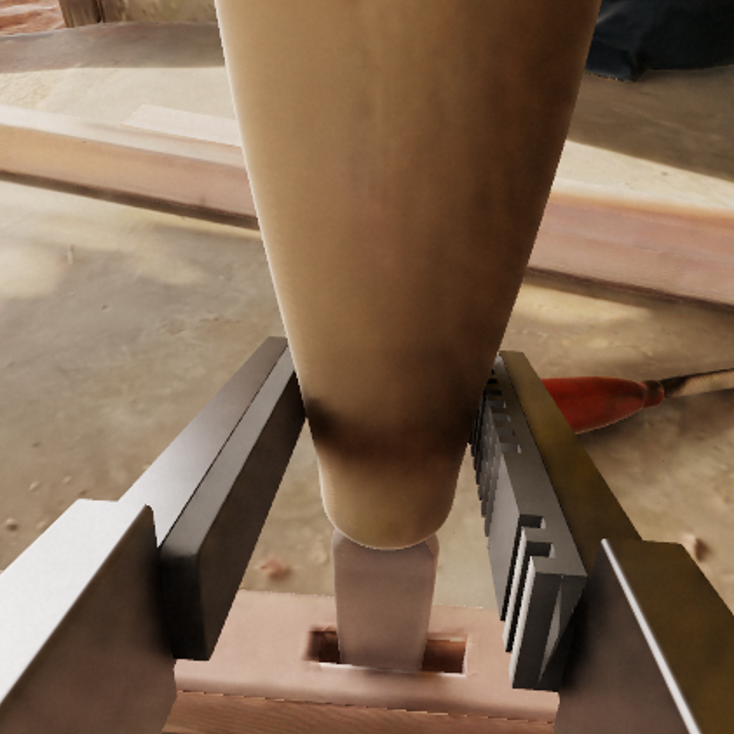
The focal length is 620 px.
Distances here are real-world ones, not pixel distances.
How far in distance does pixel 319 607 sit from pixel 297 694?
0.086 ft

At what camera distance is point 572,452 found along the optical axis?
63 mm

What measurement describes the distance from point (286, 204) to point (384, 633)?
0.417 feet

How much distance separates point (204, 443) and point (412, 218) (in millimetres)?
30

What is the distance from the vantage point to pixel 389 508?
91 mm

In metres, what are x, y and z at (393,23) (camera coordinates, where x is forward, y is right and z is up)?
(0.043, 0.002, 0.022)

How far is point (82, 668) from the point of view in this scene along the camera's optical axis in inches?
1.34

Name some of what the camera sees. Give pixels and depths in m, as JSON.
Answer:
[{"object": "black cloth", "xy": [712, 13], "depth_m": 0.679}, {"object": "chisel", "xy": [389, 23], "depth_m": 0.043}]

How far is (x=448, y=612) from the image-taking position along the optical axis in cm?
17.6

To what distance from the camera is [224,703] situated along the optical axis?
166 millimetres

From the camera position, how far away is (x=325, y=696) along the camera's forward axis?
0.522 feet

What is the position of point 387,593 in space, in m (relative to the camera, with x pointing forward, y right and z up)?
(0.134, 0.005, -0.051)

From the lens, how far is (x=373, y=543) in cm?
10.0

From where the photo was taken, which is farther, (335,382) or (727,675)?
(335,382)

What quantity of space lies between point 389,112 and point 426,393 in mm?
32

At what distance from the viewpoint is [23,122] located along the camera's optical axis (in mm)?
487

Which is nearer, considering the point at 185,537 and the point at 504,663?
the point at 185,537

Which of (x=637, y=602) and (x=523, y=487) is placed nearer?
(x=637, y=602)
